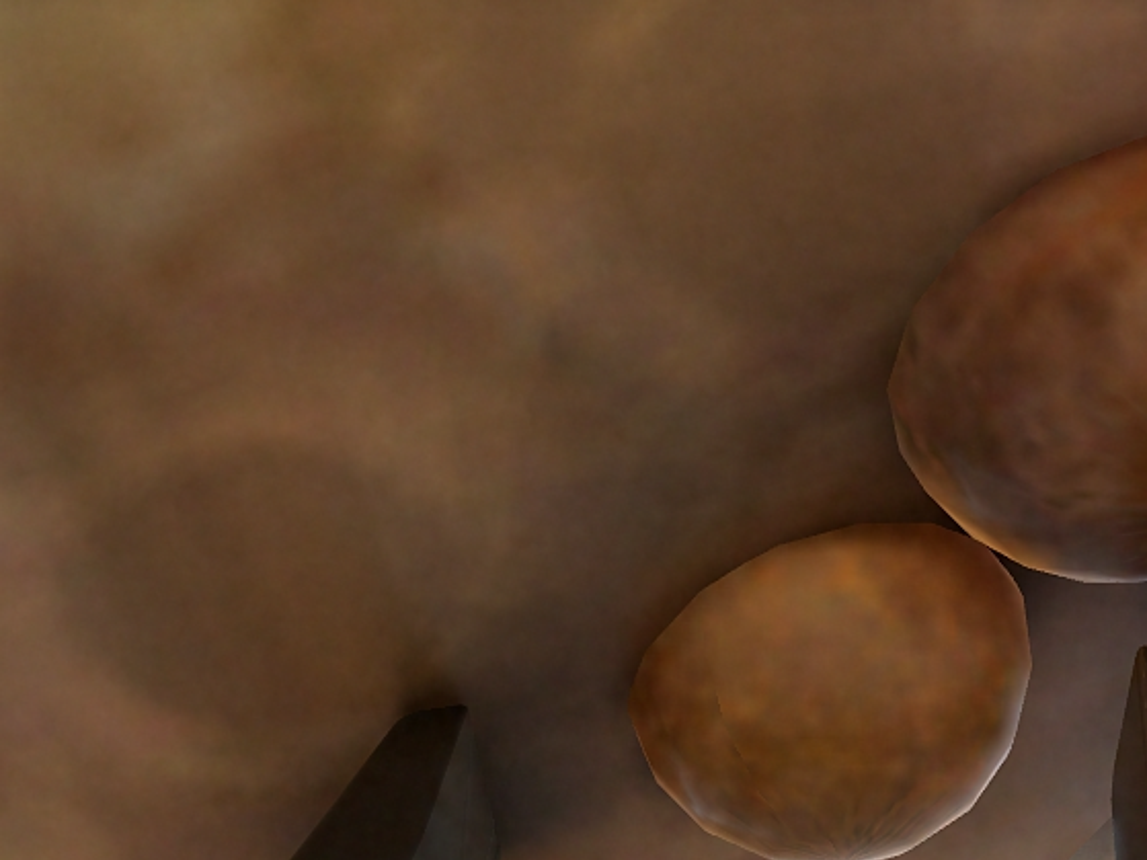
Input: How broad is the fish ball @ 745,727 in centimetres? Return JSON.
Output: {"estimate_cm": 2.4}
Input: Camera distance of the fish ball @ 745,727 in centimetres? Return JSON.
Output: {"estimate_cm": 10.4}
